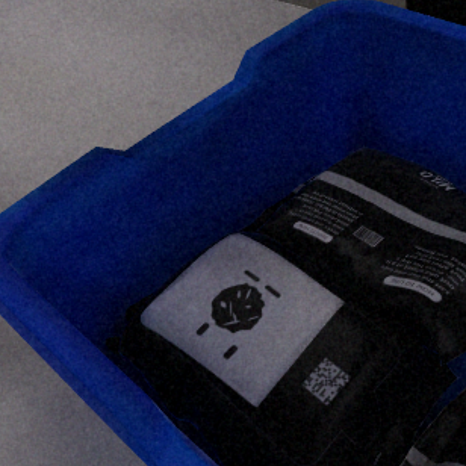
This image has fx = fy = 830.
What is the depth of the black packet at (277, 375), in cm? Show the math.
Real size ~ 7.8 cm
Edge pixels: (214, 454), (346, 292)
Size in pixels = sqrt((346 - 214)**2 + (454 - 292)**2) = 209 px
Distance = focal length * real size / size in pixels = 830 * 7.8 / 209 = 31.0 cm
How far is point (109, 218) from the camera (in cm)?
35.3
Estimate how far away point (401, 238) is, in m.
0.342
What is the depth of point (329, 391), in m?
0.295
